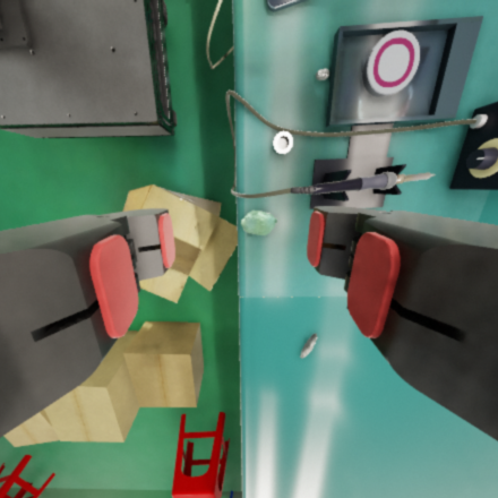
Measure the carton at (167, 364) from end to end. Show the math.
Physical span ≈ 45.7 cm
Edges: (126, 364), (203, 364)
Apparent span = 203 - 126 = 77 px
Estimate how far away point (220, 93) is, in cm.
93.2
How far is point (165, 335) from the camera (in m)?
1.236
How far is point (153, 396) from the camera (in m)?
1.210
